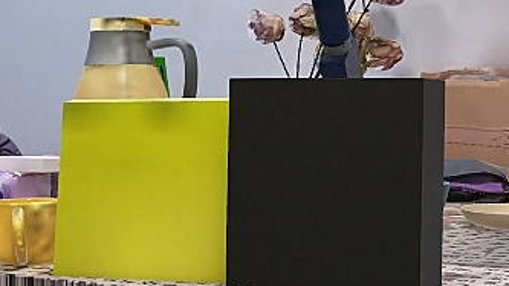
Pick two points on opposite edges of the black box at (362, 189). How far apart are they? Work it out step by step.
Real size ~ 22.1 cm
Opposite edges: (227, 187), (443, 191)
Apparent size = sqrt((443 - 227)**2 + (191 - 187)**2) = 216 px
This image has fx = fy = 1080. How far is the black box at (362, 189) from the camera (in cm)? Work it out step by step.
Distance from the camera = focal length * real size / apparent size = 1080 * 22.1 / 216 = 110.5 cm
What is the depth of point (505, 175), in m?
2.16
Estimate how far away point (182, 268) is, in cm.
117.6
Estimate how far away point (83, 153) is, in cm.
121.7
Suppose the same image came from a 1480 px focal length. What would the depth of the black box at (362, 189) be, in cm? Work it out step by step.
Distance from the camera = focal length * real size / apparent size = 1480 * 22.1 / 216 = 151.4 cm
